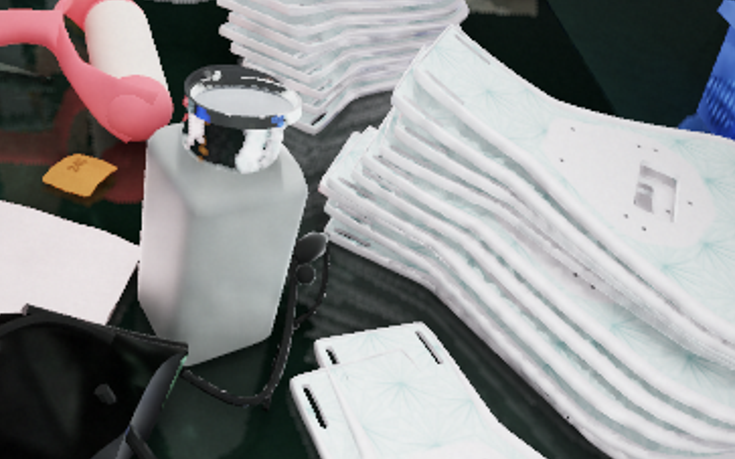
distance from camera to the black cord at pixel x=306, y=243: 0.343 metres
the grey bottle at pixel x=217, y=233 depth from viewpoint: 0.268 metres
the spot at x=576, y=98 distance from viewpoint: 0.652 metres
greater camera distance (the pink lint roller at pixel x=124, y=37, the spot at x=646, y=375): the pink lint roller at pixel x=124, y=37
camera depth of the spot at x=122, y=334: 0.254 metres
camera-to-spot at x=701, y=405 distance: 0.312 metres
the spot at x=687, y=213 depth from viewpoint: 0.360 metres
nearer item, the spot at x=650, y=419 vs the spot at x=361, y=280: the spot at x=650, y=419
